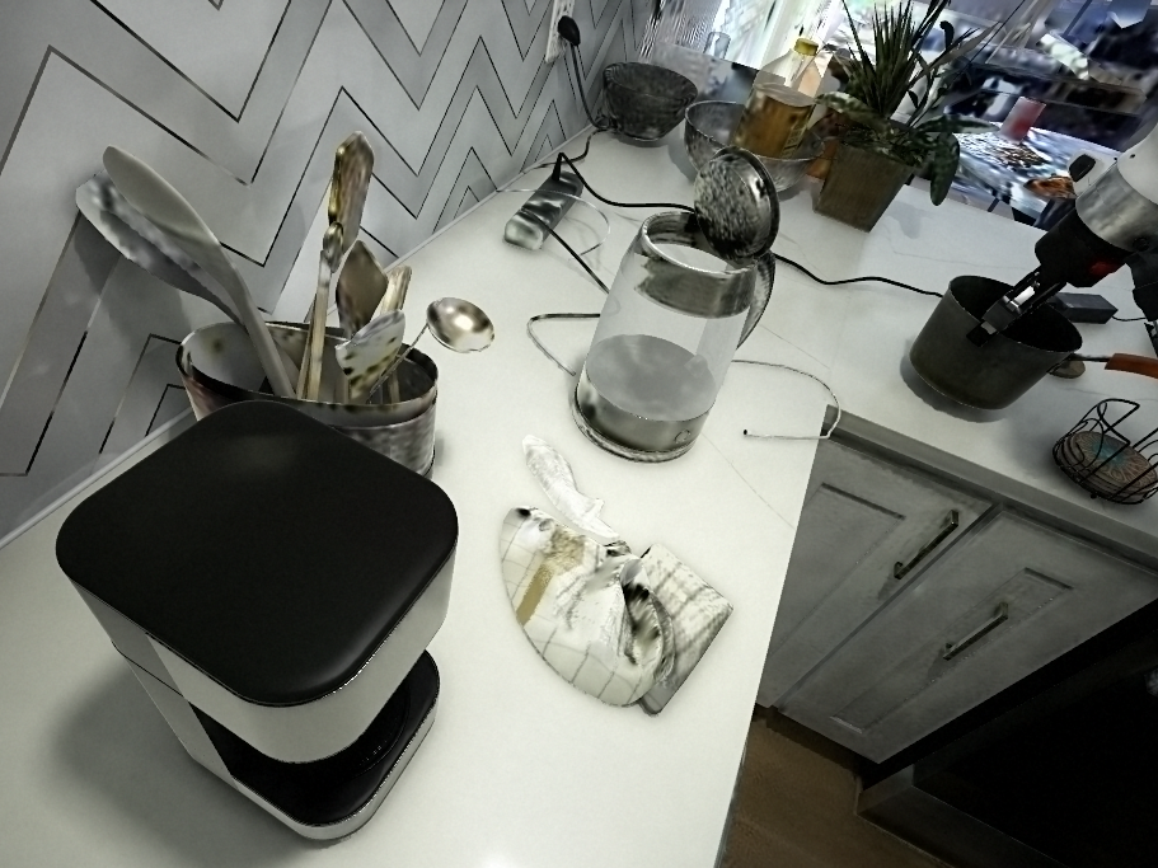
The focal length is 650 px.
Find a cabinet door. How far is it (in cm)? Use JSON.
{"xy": [1067, 585], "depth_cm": 90.5}
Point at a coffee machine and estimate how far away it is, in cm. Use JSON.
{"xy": [265, 515], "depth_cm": 32.5}
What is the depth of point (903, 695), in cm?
120.0
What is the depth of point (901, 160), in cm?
117.1
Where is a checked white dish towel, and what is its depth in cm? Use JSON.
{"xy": [632, 652], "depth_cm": 56.0}
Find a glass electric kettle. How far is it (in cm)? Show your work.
Position in the image: (652, 308)
Opposite edges: (612, 439), (758, 159)
Span in the image = sqrt((758 - 612)^2 + (439 - 159)^2) = 316 px
Physical span: about 30.7 cm
Depth = focal length * physical span / span in the image = 650 * 30.7 / 316 = 63.1 cm
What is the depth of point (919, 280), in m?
1.162
